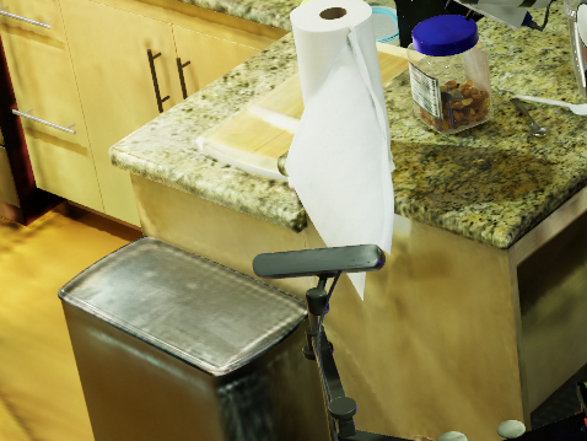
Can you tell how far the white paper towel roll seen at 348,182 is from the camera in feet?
11 feet.
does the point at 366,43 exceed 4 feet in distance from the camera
Yes
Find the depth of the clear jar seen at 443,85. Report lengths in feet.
Close to 11 feet.
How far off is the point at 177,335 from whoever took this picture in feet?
Estimated at 12 feet.
